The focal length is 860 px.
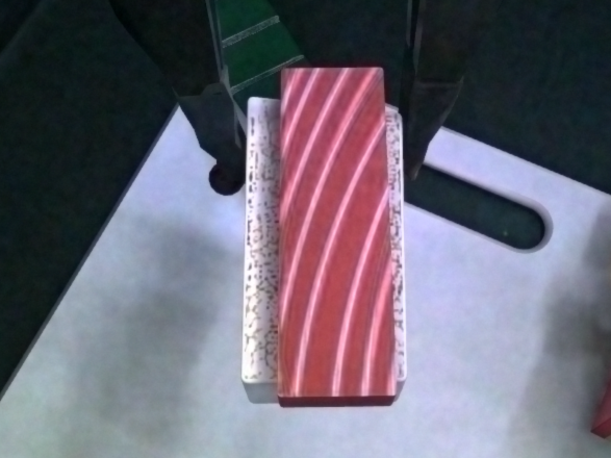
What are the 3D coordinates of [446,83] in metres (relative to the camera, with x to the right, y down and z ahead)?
(0.033, -0.034, 0.197)

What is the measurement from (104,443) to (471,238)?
176 mm

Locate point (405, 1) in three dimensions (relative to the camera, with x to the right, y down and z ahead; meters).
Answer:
(0.051, -0.116, 0.435)

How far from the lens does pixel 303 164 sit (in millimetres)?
189

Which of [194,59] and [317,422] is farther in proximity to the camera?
[317,422]

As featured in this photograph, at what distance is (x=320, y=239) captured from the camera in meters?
0.182

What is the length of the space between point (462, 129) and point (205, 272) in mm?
139

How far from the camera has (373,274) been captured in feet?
0.586

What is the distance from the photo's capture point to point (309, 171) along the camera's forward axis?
18.8 cm

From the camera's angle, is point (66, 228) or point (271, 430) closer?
point (271, 430)

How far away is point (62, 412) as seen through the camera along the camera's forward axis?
353mm

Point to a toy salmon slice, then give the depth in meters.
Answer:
(337, 221), 0.183 meters

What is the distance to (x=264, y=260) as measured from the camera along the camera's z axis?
0.192m

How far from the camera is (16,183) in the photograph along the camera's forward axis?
40.1cm

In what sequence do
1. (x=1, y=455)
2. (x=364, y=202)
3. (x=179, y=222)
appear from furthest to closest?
(x=179, y=222) → (x=1, y=455) → (x=364, y=202)

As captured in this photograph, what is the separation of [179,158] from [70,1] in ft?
0.370

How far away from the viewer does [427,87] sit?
0.197m

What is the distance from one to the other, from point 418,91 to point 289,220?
4.5 centimetres
